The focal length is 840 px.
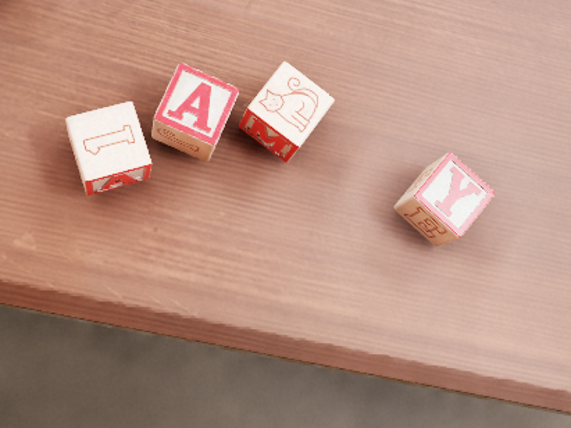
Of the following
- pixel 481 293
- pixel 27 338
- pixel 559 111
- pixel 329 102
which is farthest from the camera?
pixel 27 338

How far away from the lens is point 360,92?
423 mm

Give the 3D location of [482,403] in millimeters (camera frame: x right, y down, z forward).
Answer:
(278, 267, 1176)

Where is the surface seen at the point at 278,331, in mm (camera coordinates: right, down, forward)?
(-3, 55, 392)

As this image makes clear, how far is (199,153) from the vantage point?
39.1cm

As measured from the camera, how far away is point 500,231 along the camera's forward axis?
42.4 cm

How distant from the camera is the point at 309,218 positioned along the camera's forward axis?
1.329ft

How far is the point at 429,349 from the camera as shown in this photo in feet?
1.328

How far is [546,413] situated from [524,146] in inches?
33.80

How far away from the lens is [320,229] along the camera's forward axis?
0.405 meters

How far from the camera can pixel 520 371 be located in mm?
412

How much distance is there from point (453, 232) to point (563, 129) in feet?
0.340

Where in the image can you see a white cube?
(289, 92)

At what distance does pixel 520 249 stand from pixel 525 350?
0.051 meters

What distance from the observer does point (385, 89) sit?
1.397 ft

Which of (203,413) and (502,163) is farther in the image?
(203,413)

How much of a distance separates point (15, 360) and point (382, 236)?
2.568ft

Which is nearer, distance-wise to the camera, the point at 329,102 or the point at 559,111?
the point at 329,102
